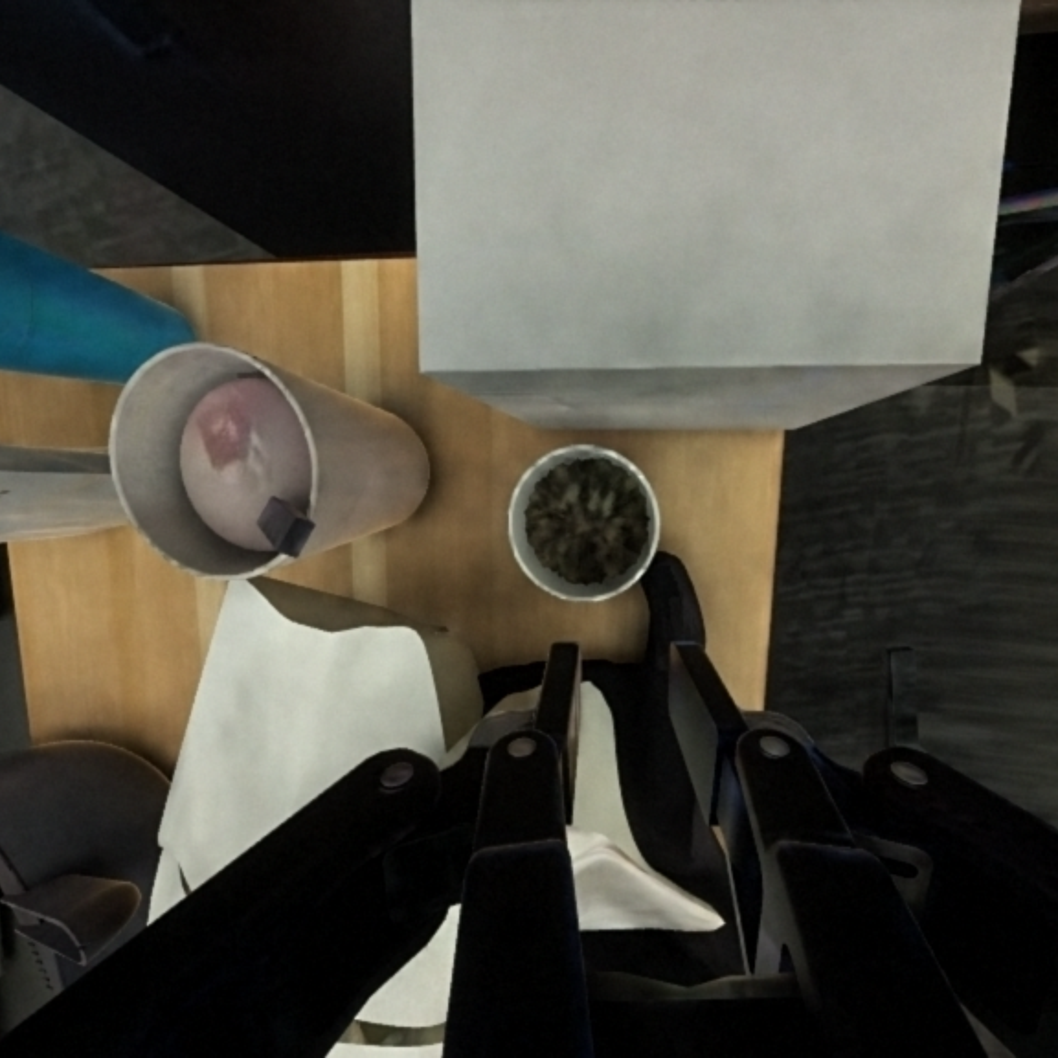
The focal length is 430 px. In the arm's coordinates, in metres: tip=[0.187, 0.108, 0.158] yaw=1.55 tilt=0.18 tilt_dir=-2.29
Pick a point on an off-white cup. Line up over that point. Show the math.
Off-white cup: pixel (377, 482)
Where the gripper would land: (635, 581)
Error right in the image ~ -0.134 m
Error up in the image ~ 0.052 m
Image right, in the arm's axes = (cos(yaw), sin(yaw)) = (cos(1.55), sin(1.55)) = (0.021, 1.000)
Image up, in the arm's axes = (-sin(yaw), cos(yaw)) = (-1.000, 0.021)
Move = error right * image right + error up * image up = -0.134 * (0.021, 1.000) + 0.052 * (-1.000, 0.021) = (-0.055, -0.133) m
Target = tip + move = (0.187, 0.108) + (-0.055, -0.133) = (0.132, -0.025) m
Length of the move = sqrt((-0.055)**2 + (-0.133)**2) = 0.144 m
Lined up already (within 0.02 m)? 0.144 >= 0.02, so no
